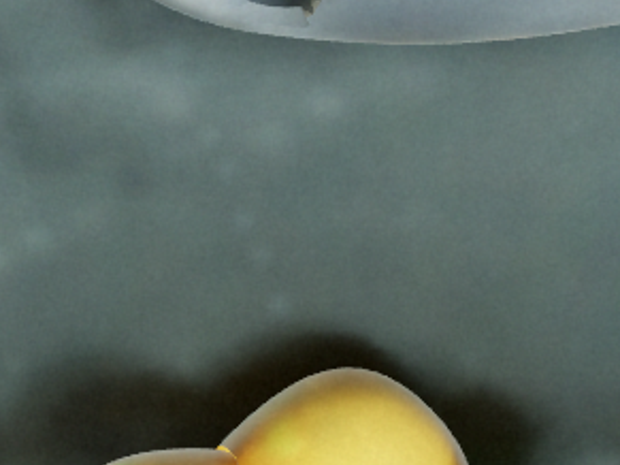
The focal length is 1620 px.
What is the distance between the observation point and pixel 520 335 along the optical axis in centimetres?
13.4

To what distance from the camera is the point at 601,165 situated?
4.75 inches

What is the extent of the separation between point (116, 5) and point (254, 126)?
1.4 cm

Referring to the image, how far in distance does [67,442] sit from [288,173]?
0.125 feet

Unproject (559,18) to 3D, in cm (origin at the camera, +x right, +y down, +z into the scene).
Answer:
(1.4, -1.2, 8.9)

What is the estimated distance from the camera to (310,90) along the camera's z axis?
11.6 centimetres

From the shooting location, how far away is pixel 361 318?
13.3cm

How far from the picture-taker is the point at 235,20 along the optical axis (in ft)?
0.32

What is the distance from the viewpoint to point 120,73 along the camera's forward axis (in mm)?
115

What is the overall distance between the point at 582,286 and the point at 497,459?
2.3 cm

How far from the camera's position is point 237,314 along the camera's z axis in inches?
5.23

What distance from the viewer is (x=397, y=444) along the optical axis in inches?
4.80

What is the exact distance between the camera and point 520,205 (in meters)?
0.12

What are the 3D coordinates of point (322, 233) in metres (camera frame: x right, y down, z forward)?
(0.001, 0.000, 0.126)

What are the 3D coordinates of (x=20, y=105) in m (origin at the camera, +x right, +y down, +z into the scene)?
(-0.021, -0.009, 0.118)

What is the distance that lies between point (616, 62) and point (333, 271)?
1.15 inches
